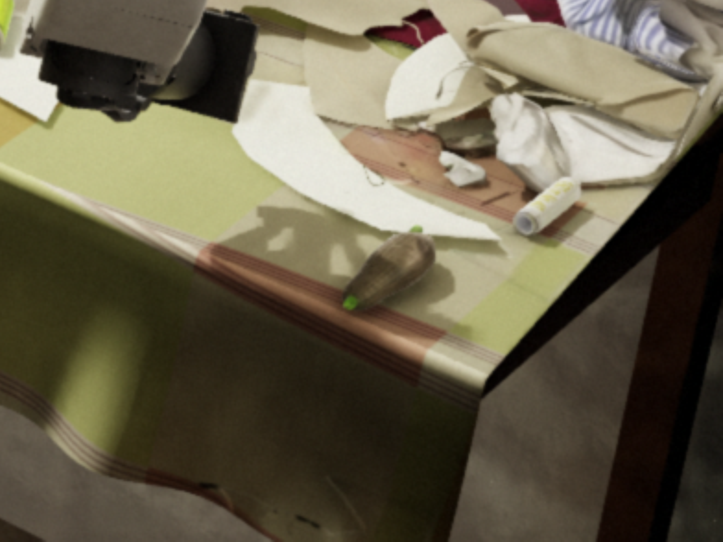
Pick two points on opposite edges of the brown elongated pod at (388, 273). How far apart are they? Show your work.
Physical size ≈ 3.2 cm
Endpoints: (372, 253), (401, 289)
Size in the image = √((401 − 372)² + (289 − 253)²) = 46 px
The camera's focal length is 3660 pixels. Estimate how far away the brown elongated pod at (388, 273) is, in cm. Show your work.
Depth = focal length × physical size / size in the image = 3660 × 3.2 / 46 = 254.6 cm
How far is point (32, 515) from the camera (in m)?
3.370
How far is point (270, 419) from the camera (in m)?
2.424
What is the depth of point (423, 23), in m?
2.711
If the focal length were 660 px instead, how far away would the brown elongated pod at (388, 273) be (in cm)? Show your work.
Depth = focal length × physical size / size in the image = 660 × 3.2 / 46 = 45.9 cm
